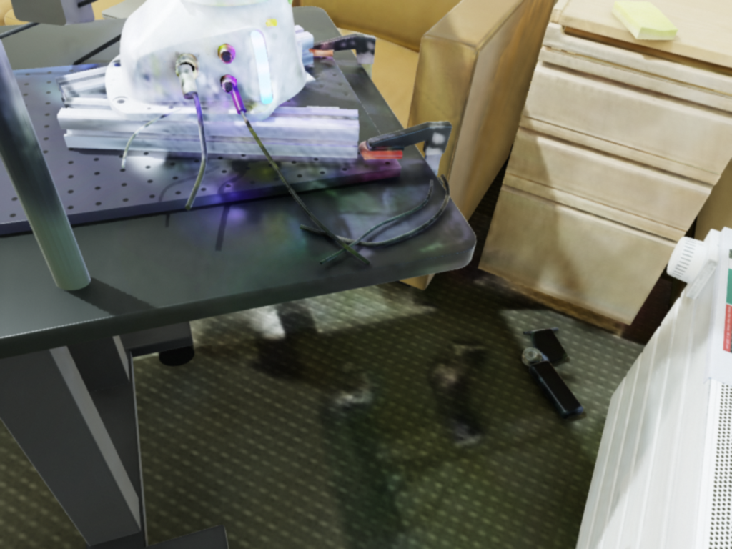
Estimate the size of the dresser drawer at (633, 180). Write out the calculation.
Actual span ≈ 38.5 cm
Opposite edges: (513, 145), (704, 202)
Apparent span = sqrt((704 - 513)^2 + (202 - 145)^2) = 199 px
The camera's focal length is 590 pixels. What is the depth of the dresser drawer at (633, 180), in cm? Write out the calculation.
Depth = focal length * actual span / apparent span = 590 * 38.5 / 199 = 114.1 cm
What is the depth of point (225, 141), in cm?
64.5
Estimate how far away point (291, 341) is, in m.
1.41
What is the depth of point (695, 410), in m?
0.67
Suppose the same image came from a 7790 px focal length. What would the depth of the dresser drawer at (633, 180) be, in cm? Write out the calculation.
Depth = focal length * actual span / apparent span = 7790 * 38.5 / 199 = 1507.1 cm
